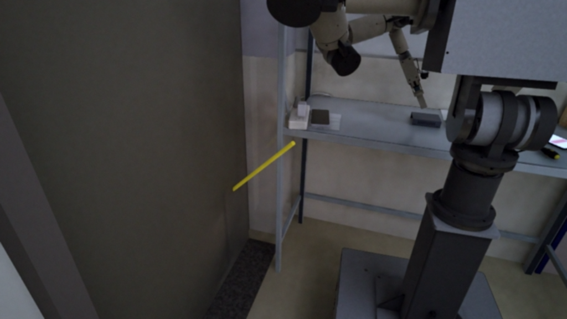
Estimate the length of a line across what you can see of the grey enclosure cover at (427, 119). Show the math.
True span: about 9.6 cm
Opposite edges: (413, 118), (441, 121)
Apparent span = sqrt((441 - 413)^2 + (121 - 118)^2) = 28 px
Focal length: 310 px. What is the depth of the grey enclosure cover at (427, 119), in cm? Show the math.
Distance from the camera = focal length * true span / apparent span = 310 * 9.6 / 28 = 106.3 cm
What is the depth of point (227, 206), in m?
1.288
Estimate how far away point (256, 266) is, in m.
1.461
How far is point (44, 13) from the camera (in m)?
0.479
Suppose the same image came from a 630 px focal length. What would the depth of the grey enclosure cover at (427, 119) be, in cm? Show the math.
Distance from the camera = focal length * true span / apparent span = 630 * 9.6 / 28 = 216.0 cm
